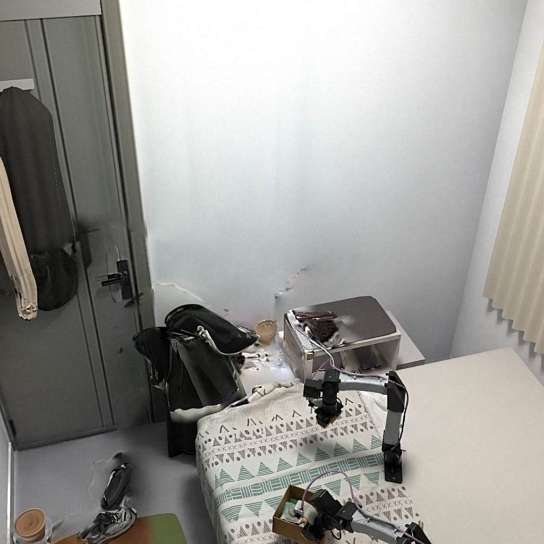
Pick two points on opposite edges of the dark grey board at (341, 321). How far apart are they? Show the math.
Physical size ≈ 45.3 cm
Edges: (294, 331), (386, 313)
Apparent size = √((386 − 294)² + (331 − 313)²) = 94 px
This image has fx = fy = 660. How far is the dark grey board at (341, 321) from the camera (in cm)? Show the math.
Depth = focal length × physical size ÷ apparent size = 660 × 45.3 ÷ 94 = 318.1 cm
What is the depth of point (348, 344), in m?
2.95
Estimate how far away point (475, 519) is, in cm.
248.8
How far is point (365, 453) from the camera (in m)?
2.72
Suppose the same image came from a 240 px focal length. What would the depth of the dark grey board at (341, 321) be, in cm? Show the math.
Depth = focal length × physical size ÷ apparent size = 240 × 45.3 ÷ 94 = 115.7 cm
